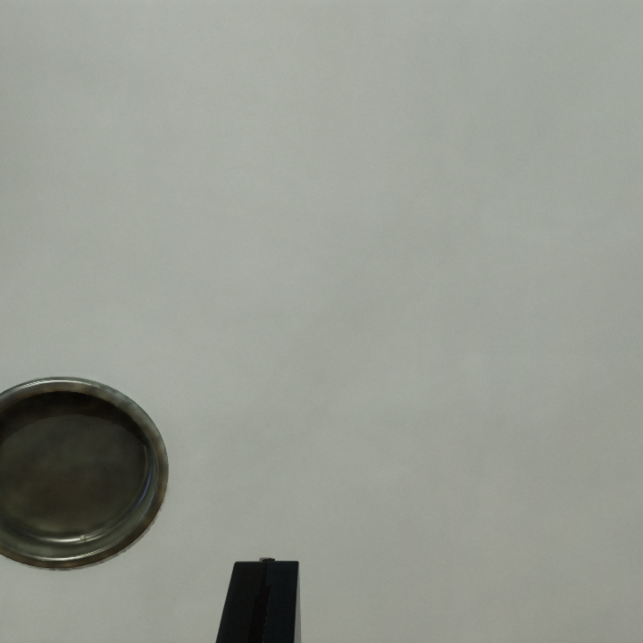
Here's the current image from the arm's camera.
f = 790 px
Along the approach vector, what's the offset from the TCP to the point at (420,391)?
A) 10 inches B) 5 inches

B

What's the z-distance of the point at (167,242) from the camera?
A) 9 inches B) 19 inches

A

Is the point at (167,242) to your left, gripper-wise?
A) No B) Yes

B

